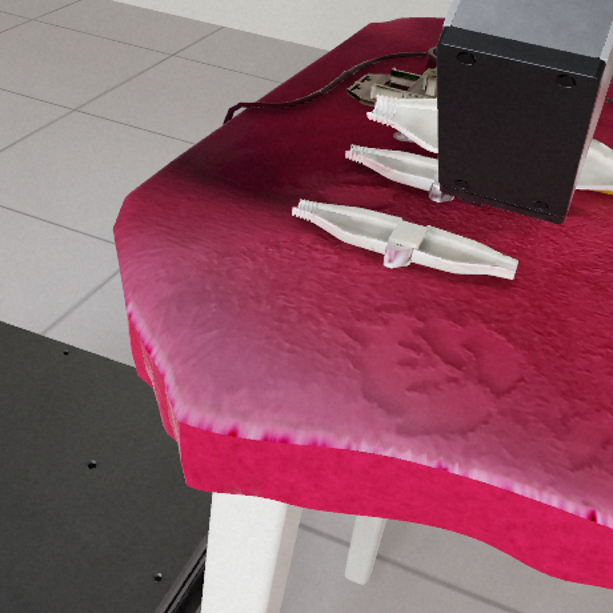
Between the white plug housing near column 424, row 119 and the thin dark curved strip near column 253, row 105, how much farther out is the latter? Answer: 220 mm
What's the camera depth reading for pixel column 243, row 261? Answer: 499 mm
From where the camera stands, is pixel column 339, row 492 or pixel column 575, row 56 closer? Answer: Pixel column 575, row 56
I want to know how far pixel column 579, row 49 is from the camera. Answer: 243 mm
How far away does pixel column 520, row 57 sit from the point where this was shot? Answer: 245 mm
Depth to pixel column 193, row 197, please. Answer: 552 mm
